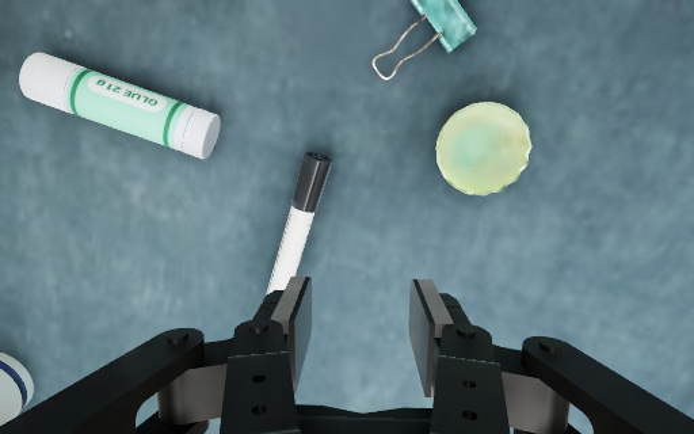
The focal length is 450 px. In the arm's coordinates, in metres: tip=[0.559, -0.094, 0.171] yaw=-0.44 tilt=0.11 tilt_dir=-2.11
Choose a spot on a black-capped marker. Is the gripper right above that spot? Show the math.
Black-capped marker: at (294, 231)
Going straight down, the gripper lands at: (362, 205)
Error right in the picture: about -0.039 m
Error up in the picture: about -0.012 m
Picture right, in the arm's axes = (cos(yaw), sin(yaw)) = (cos(-0.44), sin(-0.44)) = (0.905, -0.426)
Picture up, in the arm's axes = (-sin(yaw), cos(yaw)) = (0.426, 0.905)
Move = error right * picture right + error up * picture up = -0.039 * (0.905, -0.426) + (-0.012) * (0.426, 0.905) = (-0.040, 0.006) m
Goal = tip + move = (0.559, -0.094) + (-0.040, 0.006) = (0.519, -0.088) m
Length of the move = sqrt((-0.040)^2 + 0.006^2) = 0.040 m
Lined up (within 0.02 m)? 0.040 >= 0.02, so no
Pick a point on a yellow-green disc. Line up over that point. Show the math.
Yellow-green disc: at (498, 149)
Going straight down, the gripper lands at: (362, 205)
Error right in the picture: about 0.073 m
Error up in the picture: about 0.035 m
Picture right, in the arm's axes = (cos(yaw), sin(yaw)) = (cos(-0.44), sin(-0.44)) = (0.905, -0.426)
Picture up, in the arm's axes = (-sin(yaw), cos(yaw)) = (0.426, 0.905)
Move = error right * picture right + error up * picture up = 0.073 * (0.905, -0.426) + 0.035 * (0.426, 0.905) = (0.081, 0.001) m
Goal = tip + move = (0.559, -0.094) + (0.081, 0.001) = (0.640, -0.093) m
Length of the move = sqrt(0.081^2 + 0.001^2) = 0.081 m
Lined up before the move (within 0.02 m)? 0.081 >= 0.02, so no
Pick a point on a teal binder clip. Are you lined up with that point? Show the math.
Teal binder clip: at (456, 19)
Going straight down, the gripper lands at: (362, 205)
Error right in the picture: about 0.044 m
Error up in the picture: about 0.099 m
Picture right, in the arm's axes = (cos(yaw), sin(yaw)) = (cos(-0.44), sin(-0.44)) = (0.905, -0.426)
Picture up, in the arm's axes = (-sin(yaw), cos(yaw)) = (0.426, 0.905)
Move = error right * picture right + error up * picture up = 0.044 * (0.905, -0.426) + 0.099 * (0.426, 0.905) = (0.082, 0.071) m
Goal = tip + move = (0.559, -0.094) + (0.082, 0.071) = (0.641, -0.023) m
Length of the move = sqrt(0.082^2 + 0.071^2) = 0.108 m
Lined up (within 0.02 m)? 0.108 >= 0.02, so no
